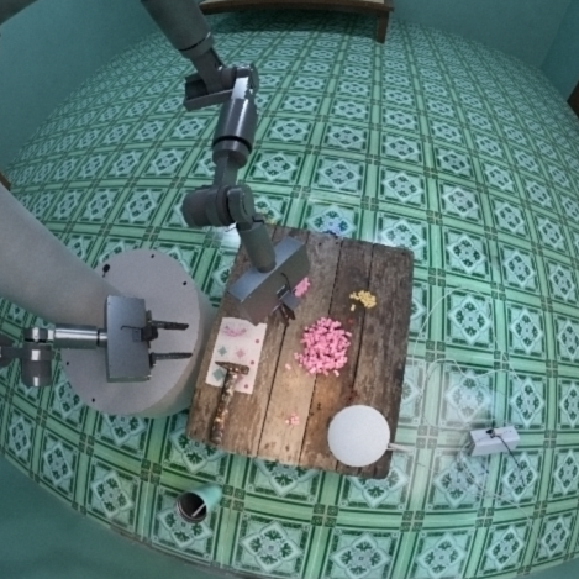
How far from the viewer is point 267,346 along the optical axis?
720 millimetres

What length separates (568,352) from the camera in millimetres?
908

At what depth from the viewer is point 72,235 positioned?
4.306 feet

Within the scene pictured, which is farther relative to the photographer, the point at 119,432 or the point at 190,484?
the point at 119,432

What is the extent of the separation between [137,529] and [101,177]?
1.784 meters

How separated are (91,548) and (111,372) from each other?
30.21 inches

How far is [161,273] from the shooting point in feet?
2.730

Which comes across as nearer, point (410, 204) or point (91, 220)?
point (410, 204)

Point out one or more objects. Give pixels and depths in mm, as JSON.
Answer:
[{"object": "white box", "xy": [496, 443], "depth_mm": 768}, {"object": "teal cylindrical container", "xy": [187, 499], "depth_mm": 696}, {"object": "white disc", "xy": [363, 446], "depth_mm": 318}, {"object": "instruction sheet", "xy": [225, 347], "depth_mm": 723}, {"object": "hammer", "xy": [229, 389], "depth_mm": 659}]

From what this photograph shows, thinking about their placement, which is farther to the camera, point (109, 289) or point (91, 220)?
point (91, 220)

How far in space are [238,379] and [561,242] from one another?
1714 mm

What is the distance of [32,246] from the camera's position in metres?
0.378

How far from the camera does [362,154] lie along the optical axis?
138.9 cm

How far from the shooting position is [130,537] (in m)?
0.733

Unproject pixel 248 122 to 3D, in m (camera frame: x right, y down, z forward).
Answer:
(-0.072, -0.282, 0.455)

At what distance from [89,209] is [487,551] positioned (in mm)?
2423

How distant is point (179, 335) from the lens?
0.751 meters

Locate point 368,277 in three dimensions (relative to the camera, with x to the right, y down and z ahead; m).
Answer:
(0.210, -0.034, 0.781)
